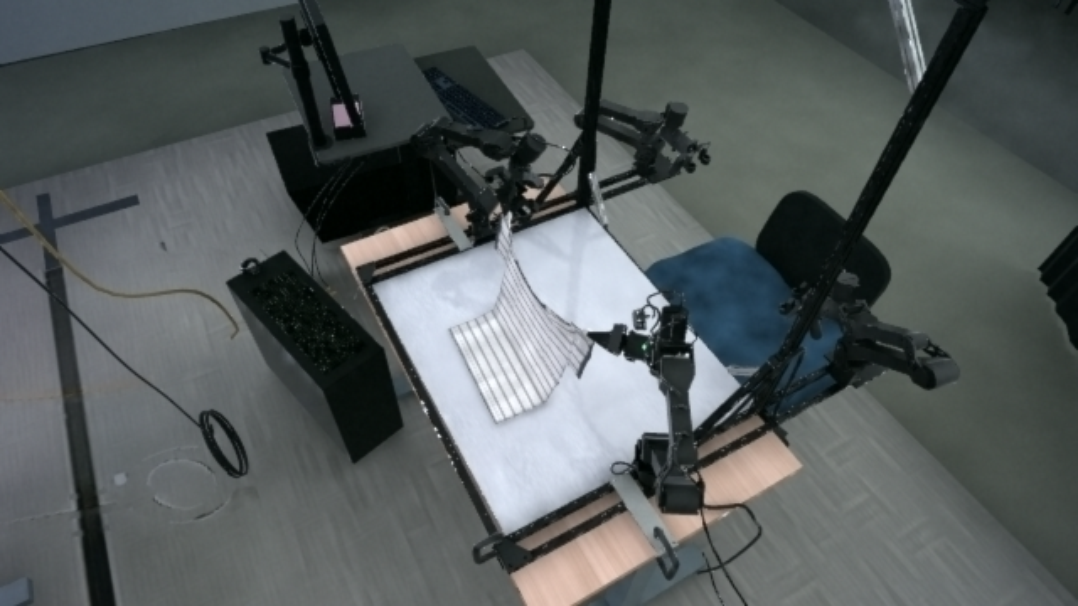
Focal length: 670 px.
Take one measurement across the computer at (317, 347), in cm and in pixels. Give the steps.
True size ≈ 79.2 cm
Edges: (242, 261), (392, 434)
Size in the image = sqrt((392 - 242)^2 + (434 - 261)^2) = 229 px
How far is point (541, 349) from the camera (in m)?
1.700
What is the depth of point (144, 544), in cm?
222.2
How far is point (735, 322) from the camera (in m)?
2.222
